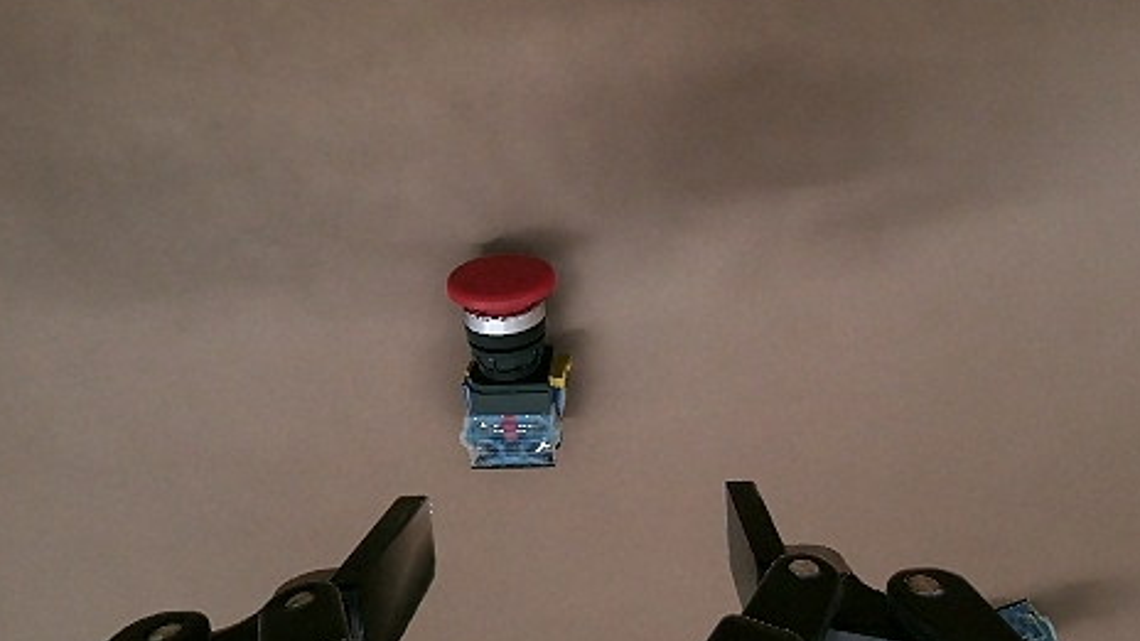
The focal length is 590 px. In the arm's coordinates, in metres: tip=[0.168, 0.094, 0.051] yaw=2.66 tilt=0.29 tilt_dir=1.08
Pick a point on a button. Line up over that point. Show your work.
Button: pixel (527, 418)
Going straight down, the gripper lands at: (599, 344)
Gap right in the picture ≈ -0.027 m
Gap up in the picture ≈ -0.013 m
Picture right, in the arm's axes = (cos(yaw), sin(yaw)) = (cos(2.66), sin(2.66)) = (-0.886, 0.463)
Picture up, in the arm's axes = (-sin(yaw), cos(yaw)) = (-0.463, -0.886)
Move = gap right · picture right + gap up · picture up = -0.027 · (-0.886, 0.463) + (-0.013) · (-0.463, -0.886) = (0.030, -0.001) m
New position = tip + move = (0.168, 0.094) + (0.030, -0.001) = (0.198, 0.093) m
Length of the move = √(0.030² + (-0.001)²) = 0.030 m
Lined up before the move (within 0.02 m)? 0.030 ≥ 0.02, so no
